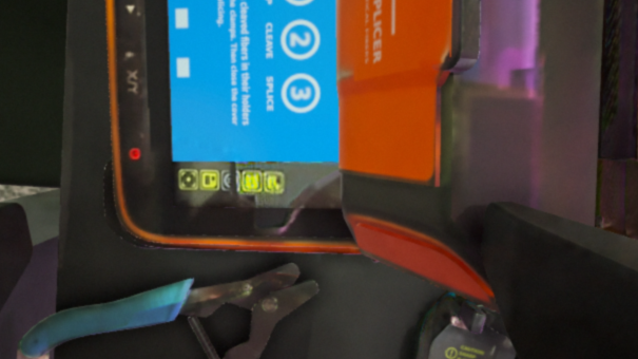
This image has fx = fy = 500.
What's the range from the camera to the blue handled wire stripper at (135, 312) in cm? 24.0 centimeters
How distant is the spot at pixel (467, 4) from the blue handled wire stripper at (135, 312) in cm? 21.6 centimeters
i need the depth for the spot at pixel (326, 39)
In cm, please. 15.8 centimeters
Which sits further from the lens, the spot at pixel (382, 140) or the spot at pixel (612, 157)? the spot at pixel (612, 157)
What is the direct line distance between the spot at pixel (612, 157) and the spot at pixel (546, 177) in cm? 8.3 centimeters
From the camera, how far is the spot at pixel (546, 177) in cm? 8.8 centimeters
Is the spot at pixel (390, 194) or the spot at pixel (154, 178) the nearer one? the spot at pixel (390, 194)
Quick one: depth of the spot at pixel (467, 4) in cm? 8.1 centimeters
